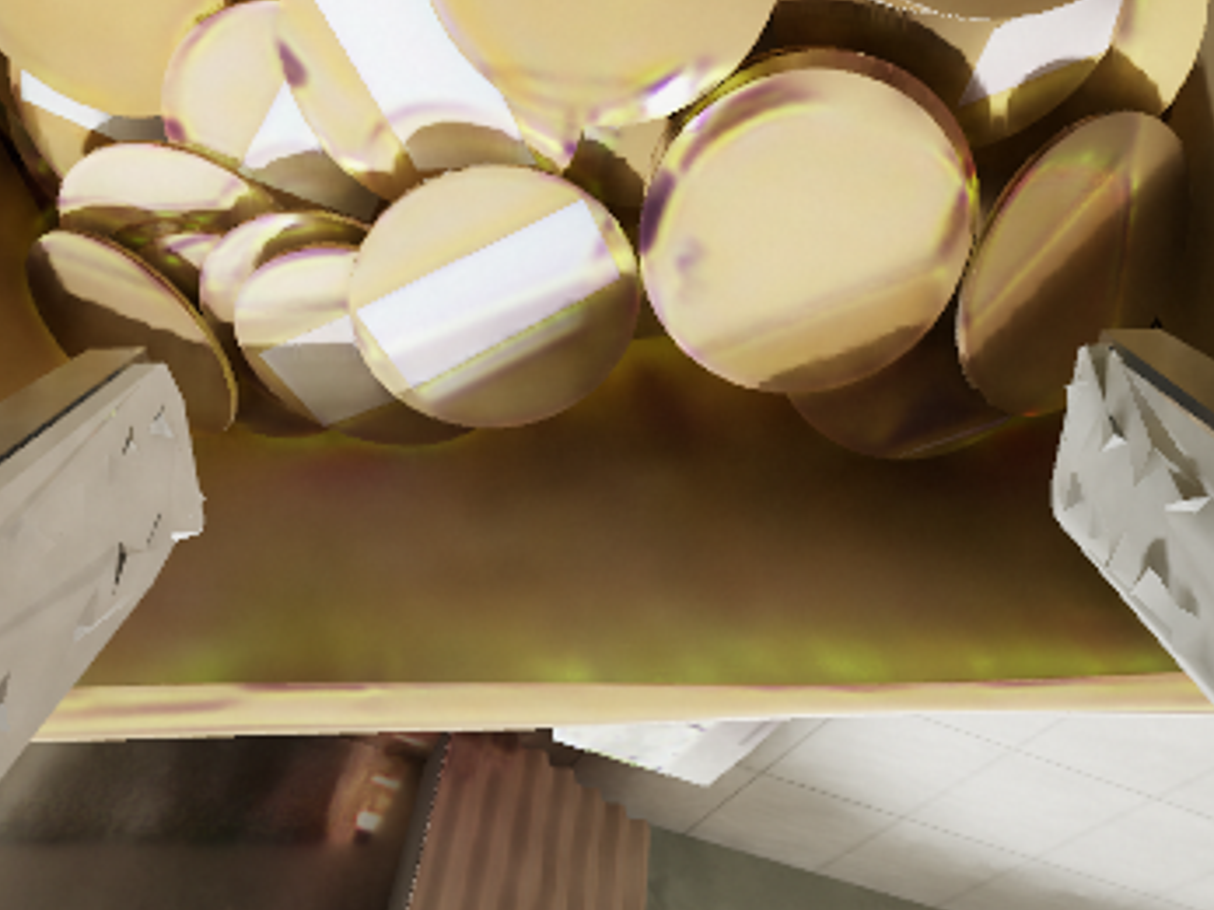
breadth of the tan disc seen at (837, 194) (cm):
5.6
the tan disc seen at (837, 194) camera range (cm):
15.0
